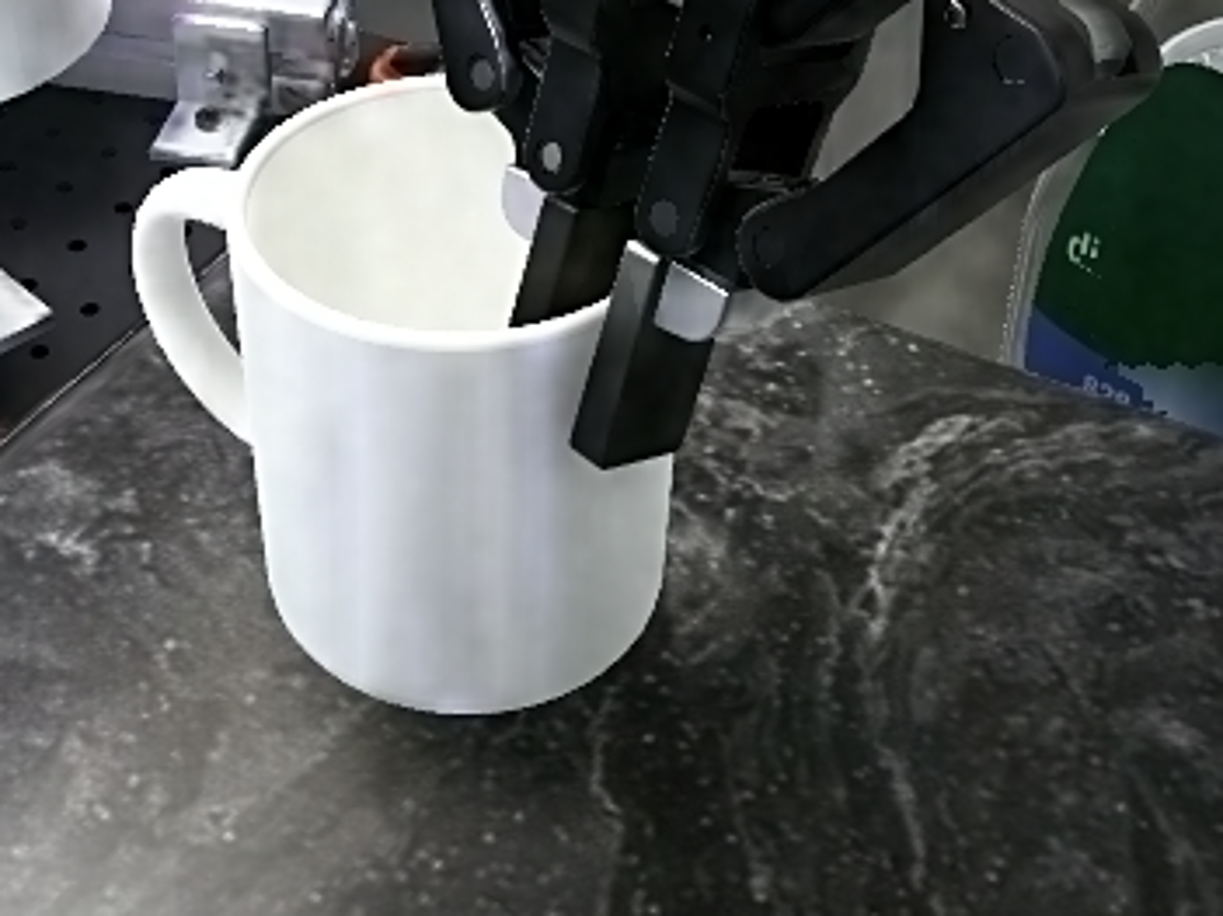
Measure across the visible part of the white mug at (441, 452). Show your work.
Physical size ≈ 11.0 cm
Opposite edges: (292, 117), (552, 699)
Size in pixels = √((552 - 292)² + (699 - 117)²) = 637 px
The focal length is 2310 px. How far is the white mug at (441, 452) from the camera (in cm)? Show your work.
Depth = focal length · physical size / size in pixels = 2310 · 11.0 / 637 = 39.9 cm
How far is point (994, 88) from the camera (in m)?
0.299
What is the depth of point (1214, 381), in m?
0.608
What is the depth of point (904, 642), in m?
0.451
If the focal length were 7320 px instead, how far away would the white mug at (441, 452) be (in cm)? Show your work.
Depth = focal length · physical size / size in pixels = 7320 · 11.0 / 637 = 126.4 cm
